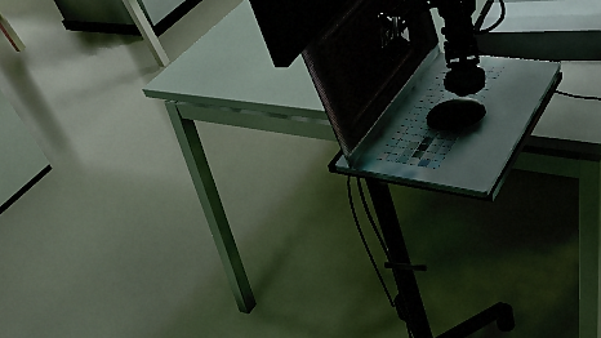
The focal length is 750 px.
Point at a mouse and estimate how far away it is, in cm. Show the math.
Location: (463, 109)
Opposite edges: (427, 121), (484, 106)
Size in the image = √((484 − 427)² + (121 − 106)²) = 59 px
True size ≈ 9.6 cm
Distance from the camera = focal length × true size ÷ size in the image = 750 × 9.6 ÷ 59 = 122.0 cm
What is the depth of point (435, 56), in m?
1.39
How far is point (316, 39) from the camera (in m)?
1.10
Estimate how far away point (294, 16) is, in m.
0.89
